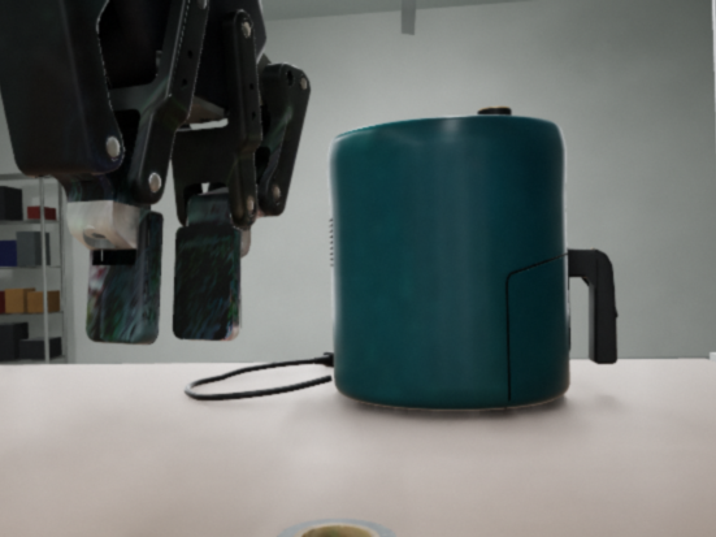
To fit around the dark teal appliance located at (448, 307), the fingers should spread 10.2 in.
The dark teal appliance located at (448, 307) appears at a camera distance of 26.5 in.
